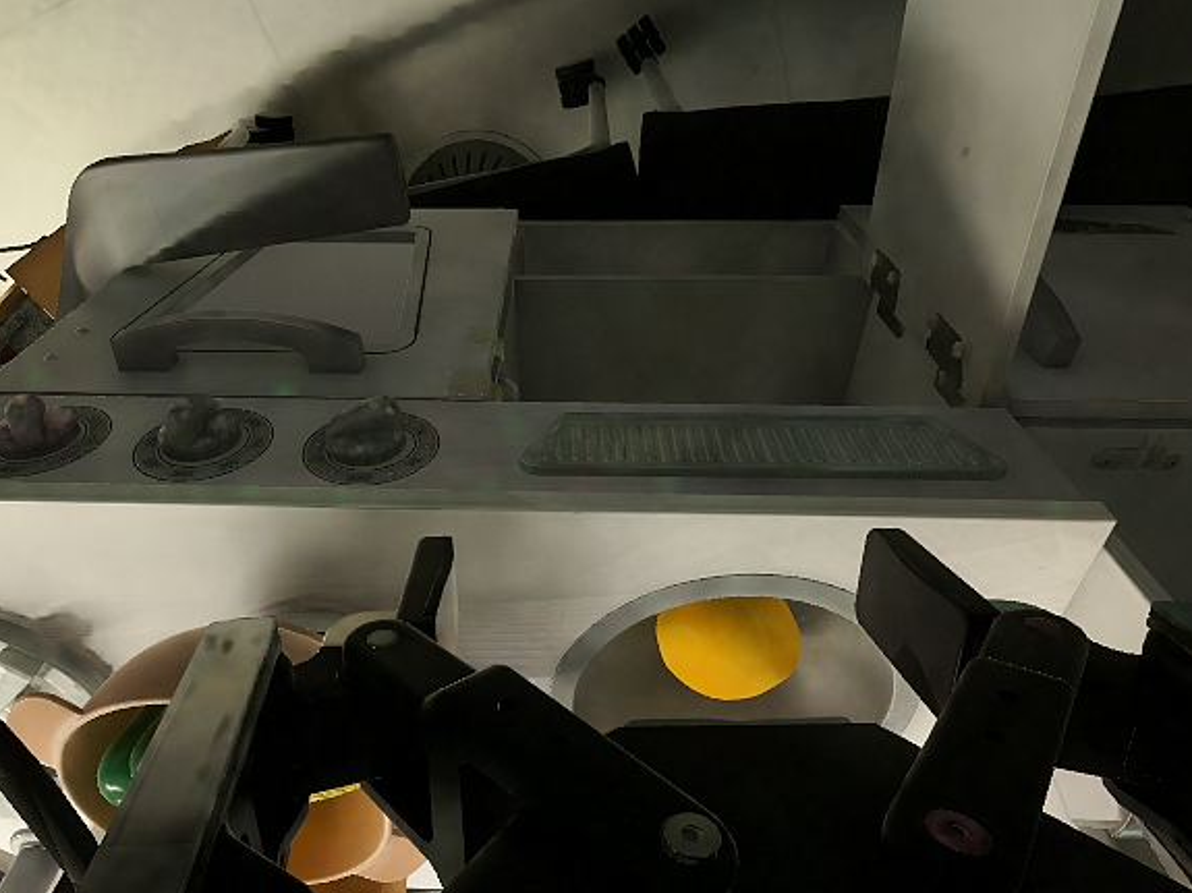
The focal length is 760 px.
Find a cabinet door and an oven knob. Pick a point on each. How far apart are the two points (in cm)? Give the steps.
Cabinet door: at (1002, 127), depth ≈ 32.5 cm
Oven knob: at (200, 423), depth ≈ 32.6 cm
Offset in the image plane ≈ 36.4 cm
Depth offset = 32.6 - 32.5 = 0.1 cm
Straight-line distance = √(offset in the image plane² + depth offset²) = √(36.4² + 0.1²) = 36.4 cm
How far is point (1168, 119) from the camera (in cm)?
57.7
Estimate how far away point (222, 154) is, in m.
0.45
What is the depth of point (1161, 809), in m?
0.11
